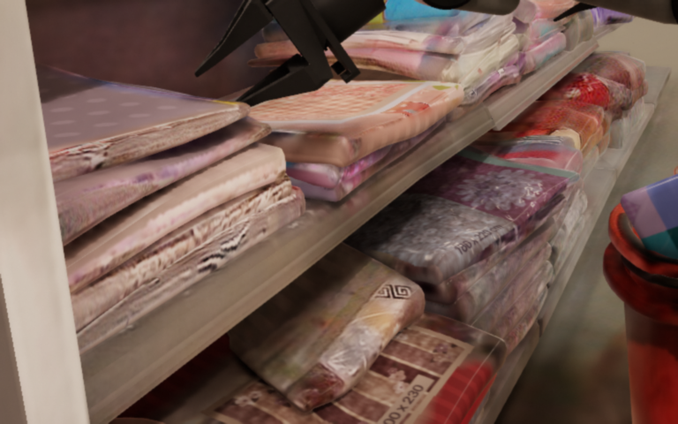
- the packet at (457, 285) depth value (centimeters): 95.1
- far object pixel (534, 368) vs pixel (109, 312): pixel (534, 368)
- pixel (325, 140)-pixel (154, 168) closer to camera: pixel (154, 168)
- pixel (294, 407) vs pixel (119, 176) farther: pixel (294, 407)
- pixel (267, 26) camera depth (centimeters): 109.8
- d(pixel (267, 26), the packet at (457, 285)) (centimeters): 43.6
